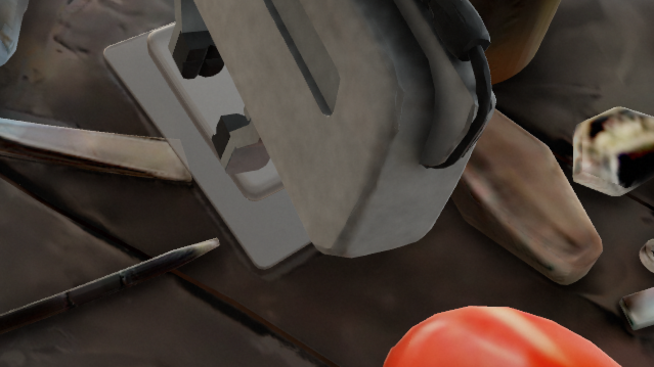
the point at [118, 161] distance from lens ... 523 mm
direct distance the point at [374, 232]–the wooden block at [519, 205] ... 203 mm
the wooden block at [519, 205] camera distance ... 506 mm
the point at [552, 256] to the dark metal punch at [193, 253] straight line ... 163 mm
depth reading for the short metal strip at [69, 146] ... 525 mm
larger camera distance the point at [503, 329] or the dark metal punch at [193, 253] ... the dark metal punch at [193, 253]
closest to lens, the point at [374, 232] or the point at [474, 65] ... the point at [474, 65]
